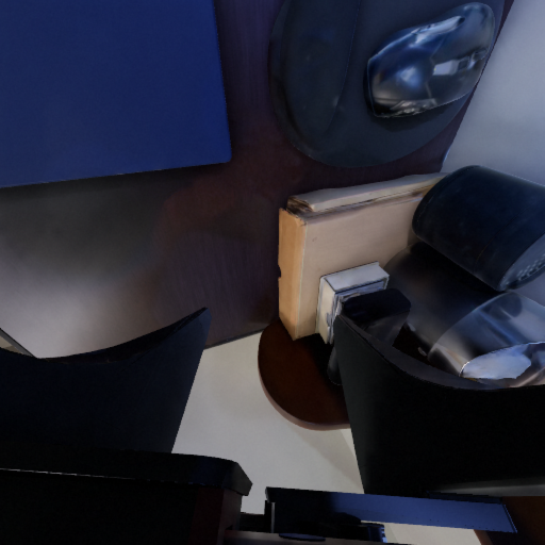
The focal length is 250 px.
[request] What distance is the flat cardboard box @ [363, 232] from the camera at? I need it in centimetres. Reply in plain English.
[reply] Maybe 28.0 cm.
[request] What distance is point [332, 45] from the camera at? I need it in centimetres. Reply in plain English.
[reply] Maybe 18.7 cm.
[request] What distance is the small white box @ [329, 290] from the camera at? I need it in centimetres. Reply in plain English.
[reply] Maybe 29.4 cm.
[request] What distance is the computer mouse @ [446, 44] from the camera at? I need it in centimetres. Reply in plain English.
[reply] Maybe 19.5 cm.
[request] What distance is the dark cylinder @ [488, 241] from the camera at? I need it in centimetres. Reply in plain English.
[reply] Maybe 22.4 cm.
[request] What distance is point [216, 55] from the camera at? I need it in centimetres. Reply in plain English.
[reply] Maybe 16.7 cm.
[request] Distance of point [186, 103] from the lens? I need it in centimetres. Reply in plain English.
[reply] 17.7 cm or so.
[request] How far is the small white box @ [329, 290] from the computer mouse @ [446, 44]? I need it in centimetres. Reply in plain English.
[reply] It's about 23.6 cm.
